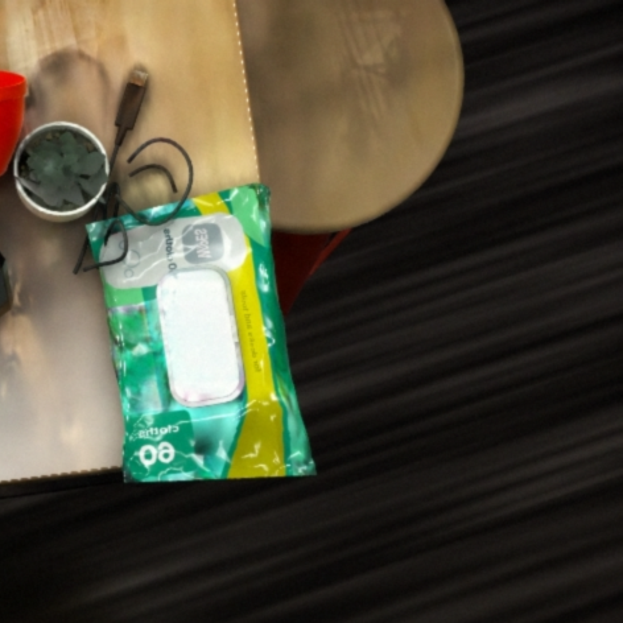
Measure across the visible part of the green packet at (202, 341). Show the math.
Real size: about 15.0 cm
Edge pixels: (111, 357), (284, 328)
Apparent size = sqrt((284 - 111)^2 + (357 - 328)^2) = 175 px
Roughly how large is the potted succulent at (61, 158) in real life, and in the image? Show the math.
Real size: about 8.5 cm
Edge pixels: (61, 121), (61, 221)
Apparent size = 221 - 121 = 100 px
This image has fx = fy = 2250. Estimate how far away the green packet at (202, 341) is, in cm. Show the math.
Distance from the camera = focal length * real size / apparent size = 2250 * 15.0 / 175 = 192.9 cm
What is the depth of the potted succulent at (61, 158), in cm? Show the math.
Distance from the camera = focal length * real size / apparent size = 2250 * 8.5 / 100 = 191.2 cm
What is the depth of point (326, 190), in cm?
230.2
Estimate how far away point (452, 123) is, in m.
2.322
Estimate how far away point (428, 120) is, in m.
2.320
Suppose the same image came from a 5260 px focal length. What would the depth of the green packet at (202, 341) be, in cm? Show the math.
Distance from the camera = focal length * real size / apparent size = 5260 * 15.0 / 175 = 450.9 cm
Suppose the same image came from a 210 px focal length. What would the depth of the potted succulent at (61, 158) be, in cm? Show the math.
Distance from the camera = focal length * real size / apparent size = 210 * 8.5 / 100 = 17.9 cm
